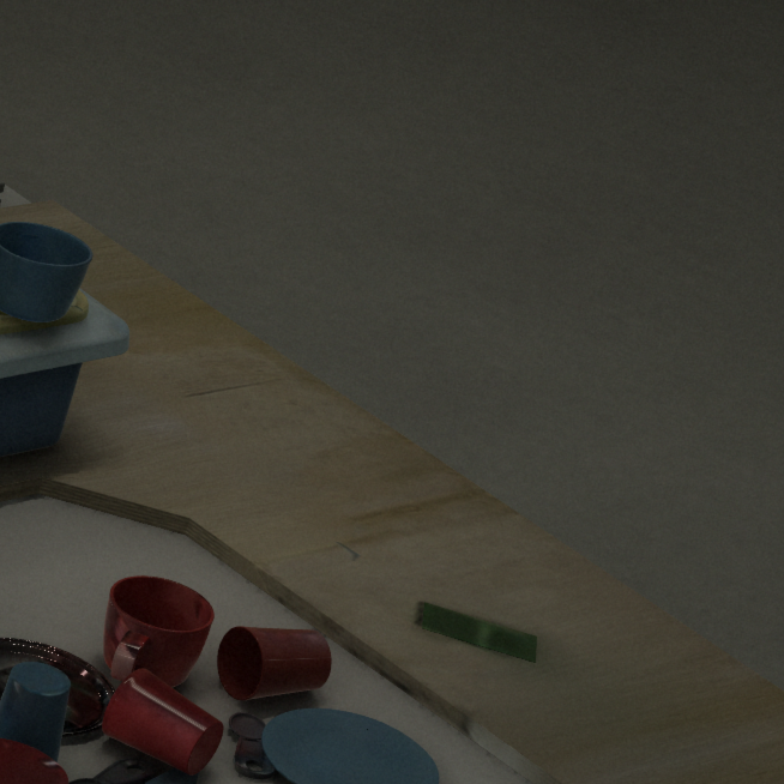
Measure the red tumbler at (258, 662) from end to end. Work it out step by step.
Actual size: about 6.4 cm
Edges: (216, 662), (331, 662)
Size in pixels = 331 - 216 = 115 px
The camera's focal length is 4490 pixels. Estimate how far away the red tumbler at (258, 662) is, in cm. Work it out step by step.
Depth = focal length * actual size / size in pixels = 4490 * 6.4 / 115 = 249.9 cm
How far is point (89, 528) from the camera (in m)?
2.600
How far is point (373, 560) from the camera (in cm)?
262.9
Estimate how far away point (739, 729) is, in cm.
256.1
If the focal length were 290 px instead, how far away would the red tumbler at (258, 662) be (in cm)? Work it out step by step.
Depth = focal length * actual size / size in pixels = 290 * 6.4 / 115 = 16.1 cm
